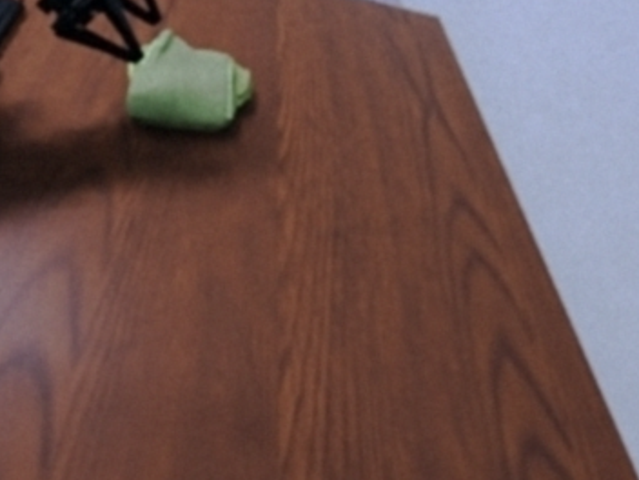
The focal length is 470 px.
**Question:** Can you tell me whether the spot at pixel column 500, row 11 or the light green cloth at column 169, row 68 is closer to the camera?
**Answer:** The light green cloth at column 169, row 68.

**Question:** Distance of the spot at pixel column 345, row 344 from the lens?
**Answer:** 49.3 cm.

**Question:** which one closer to camera, the spot at pixel column 302, row 417 or the spot at pixel column 46, row 30?
**Answer:** The spot at pixel column 302, row 417.

**Question:** Say the depth of the spot at pixel column 102, row 360.
**Answer:** 38.7 cm.

